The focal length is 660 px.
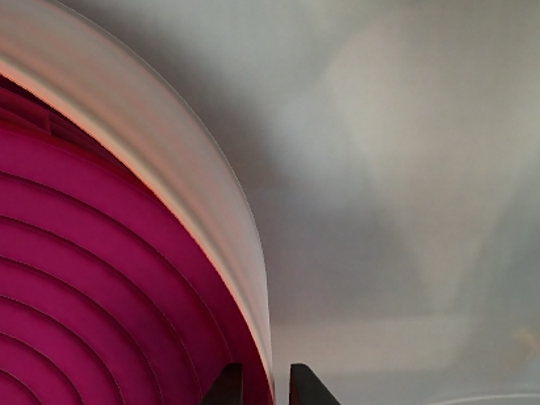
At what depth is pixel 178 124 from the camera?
12.0cm

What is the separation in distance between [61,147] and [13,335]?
36 millimetres

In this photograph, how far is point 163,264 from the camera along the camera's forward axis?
0.111 meters

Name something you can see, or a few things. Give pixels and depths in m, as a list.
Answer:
- round container (0, 36): 0.094 m

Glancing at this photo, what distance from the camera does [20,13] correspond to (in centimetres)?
10.8

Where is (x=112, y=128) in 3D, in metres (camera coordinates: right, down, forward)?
(-0.022, -0.010, 0.093)

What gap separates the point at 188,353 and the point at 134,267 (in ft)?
0.067

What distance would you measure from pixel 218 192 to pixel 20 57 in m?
0.042

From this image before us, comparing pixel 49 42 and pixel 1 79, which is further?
pixel 1 79

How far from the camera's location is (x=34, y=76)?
0.088 meters

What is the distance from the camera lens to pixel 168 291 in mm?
112

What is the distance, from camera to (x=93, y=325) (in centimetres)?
11.3

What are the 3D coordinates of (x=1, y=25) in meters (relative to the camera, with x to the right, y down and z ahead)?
(-0.040, -0.026, 0.098)

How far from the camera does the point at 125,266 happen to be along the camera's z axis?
0.109 m

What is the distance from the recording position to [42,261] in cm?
10.7
